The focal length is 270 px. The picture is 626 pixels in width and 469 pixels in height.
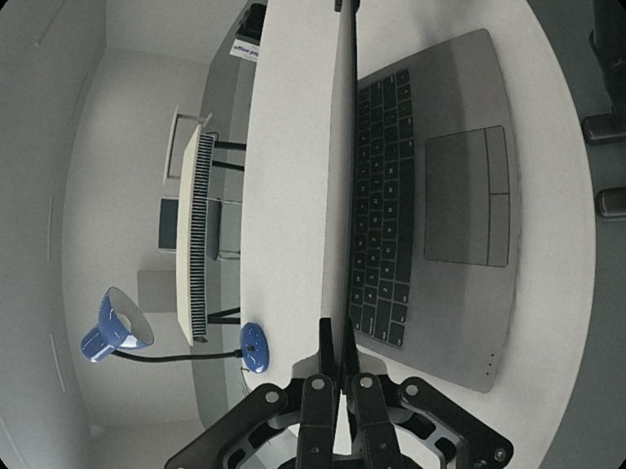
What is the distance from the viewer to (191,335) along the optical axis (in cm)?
122.8

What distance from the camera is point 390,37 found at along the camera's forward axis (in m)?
0.25

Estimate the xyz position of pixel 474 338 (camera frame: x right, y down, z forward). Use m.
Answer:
(0.122, 0.079, 0.164)

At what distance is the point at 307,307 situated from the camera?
0.36 metres

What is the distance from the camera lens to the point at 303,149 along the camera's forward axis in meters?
0.39

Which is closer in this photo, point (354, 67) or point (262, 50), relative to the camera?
point (354, 67)

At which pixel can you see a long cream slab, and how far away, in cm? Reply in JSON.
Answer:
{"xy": [196, 287], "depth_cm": 127.7}

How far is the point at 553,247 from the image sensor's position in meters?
0.13

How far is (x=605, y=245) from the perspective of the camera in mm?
439

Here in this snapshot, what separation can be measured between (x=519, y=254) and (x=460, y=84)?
0.15m

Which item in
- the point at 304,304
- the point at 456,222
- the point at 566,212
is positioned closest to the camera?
the point at 566,212

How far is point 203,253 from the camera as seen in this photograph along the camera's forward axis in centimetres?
129.2

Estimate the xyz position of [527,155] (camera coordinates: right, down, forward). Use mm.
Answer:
(158, -58, 144)

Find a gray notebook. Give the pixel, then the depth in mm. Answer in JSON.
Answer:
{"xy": [430, 176], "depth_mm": 206}

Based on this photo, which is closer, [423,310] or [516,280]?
[516,280]

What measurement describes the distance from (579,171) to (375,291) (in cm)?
20.9

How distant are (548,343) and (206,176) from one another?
1457 millimetres

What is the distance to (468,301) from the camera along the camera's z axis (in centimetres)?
17.3

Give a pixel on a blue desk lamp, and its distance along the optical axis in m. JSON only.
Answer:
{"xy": [116, 330], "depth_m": 0.295}

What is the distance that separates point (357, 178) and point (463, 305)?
16.9 cm
